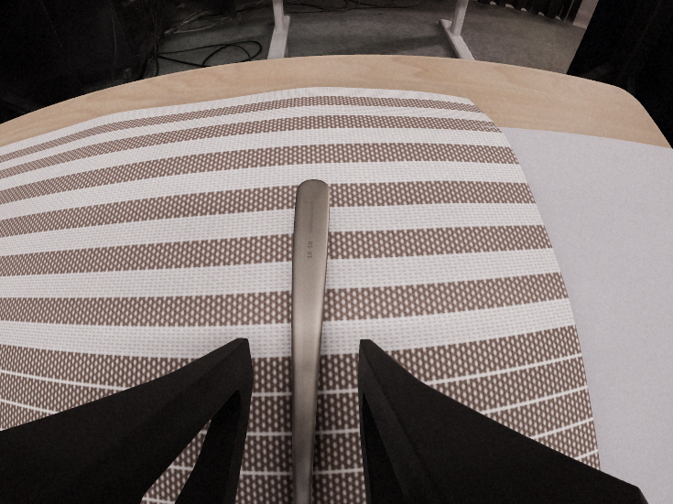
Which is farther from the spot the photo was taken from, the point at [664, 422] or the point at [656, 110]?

The point at [656, 110] is farther.

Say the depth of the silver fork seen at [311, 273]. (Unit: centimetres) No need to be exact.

Estimated at 12 centimetres.

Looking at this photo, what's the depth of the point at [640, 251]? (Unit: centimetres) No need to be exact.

13 centimetres, roughly.

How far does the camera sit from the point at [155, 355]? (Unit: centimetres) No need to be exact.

It's 11 centimetres away.

